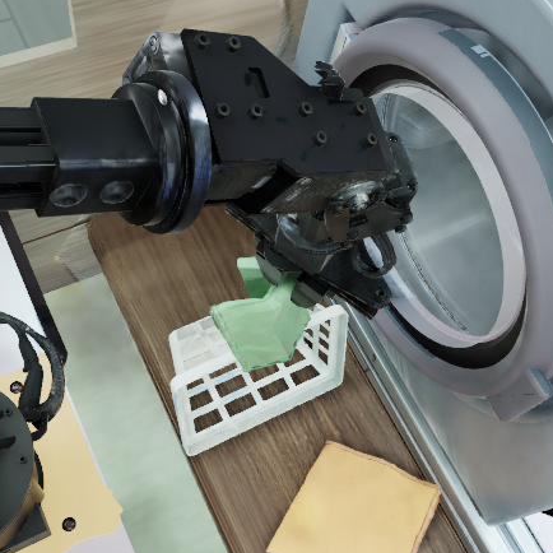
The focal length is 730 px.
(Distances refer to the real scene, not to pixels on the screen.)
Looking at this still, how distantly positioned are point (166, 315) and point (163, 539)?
0.22 m

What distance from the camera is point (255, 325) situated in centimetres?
45.5

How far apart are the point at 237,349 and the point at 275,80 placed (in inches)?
10.86

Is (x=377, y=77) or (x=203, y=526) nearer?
(x=377, y=77)

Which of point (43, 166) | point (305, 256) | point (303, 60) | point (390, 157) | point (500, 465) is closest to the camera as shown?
point (43, 166)

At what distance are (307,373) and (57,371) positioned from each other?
0.25 m

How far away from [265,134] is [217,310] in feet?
0.72

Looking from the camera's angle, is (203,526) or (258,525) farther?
(203,526)

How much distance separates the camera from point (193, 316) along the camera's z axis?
2.124 ft

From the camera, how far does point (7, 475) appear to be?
0.39 meters

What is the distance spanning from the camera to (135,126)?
0.21 m

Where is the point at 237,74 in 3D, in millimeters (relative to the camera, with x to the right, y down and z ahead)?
(-12, -63, 229)

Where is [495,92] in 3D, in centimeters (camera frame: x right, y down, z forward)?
(10.7, -9.0, 35.9)

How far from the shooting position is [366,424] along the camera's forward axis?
626mm

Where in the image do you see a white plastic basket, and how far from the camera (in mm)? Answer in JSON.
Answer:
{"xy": [207, 354], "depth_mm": 617}

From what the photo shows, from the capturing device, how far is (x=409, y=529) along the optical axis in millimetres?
582

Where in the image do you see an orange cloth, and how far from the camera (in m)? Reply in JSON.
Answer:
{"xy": [324, 530], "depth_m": 0.575}

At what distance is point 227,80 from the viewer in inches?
8.86

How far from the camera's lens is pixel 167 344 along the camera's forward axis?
0.63 metres
